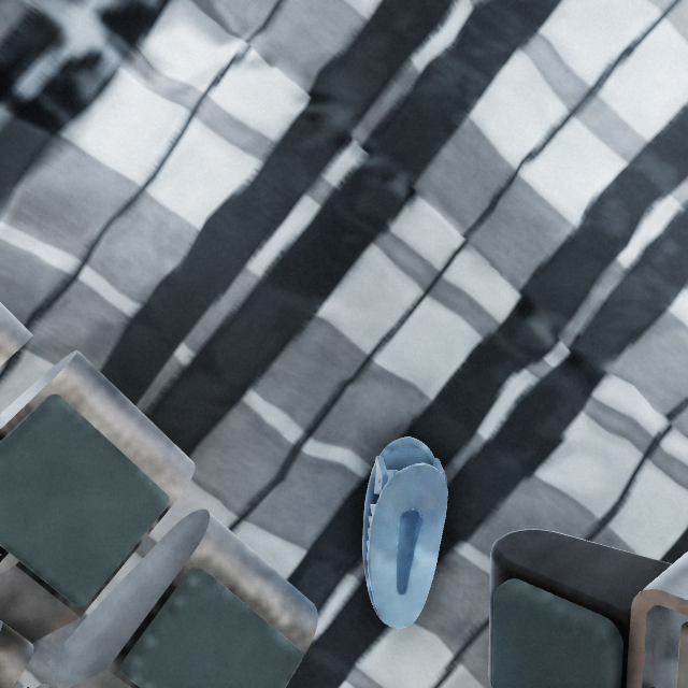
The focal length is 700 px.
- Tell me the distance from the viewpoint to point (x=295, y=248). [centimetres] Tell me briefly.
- Point (x=295, y=248) sits 14.0 cm from the camera.
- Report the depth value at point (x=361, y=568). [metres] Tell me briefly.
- Relative to the camera, point (x=361, y=568) sits at a depth of 0.161 m.
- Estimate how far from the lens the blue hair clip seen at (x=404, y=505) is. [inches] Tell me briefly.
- From the lens, the blue hair clip seen at (x=404, y=505) is about 5.4 in away.
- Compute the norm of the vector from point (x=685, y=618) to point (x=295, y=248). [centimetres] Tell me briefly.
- The distance from point (x=685, y=618) to point (x=295, y=248) is 9.2 cm.
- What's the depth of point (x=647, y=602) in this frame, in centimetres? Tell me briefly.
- The estimated depth of point (x=647, y=602) from the camera is 8.6 cm.
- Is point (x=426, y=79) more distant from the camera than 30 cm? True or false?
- false
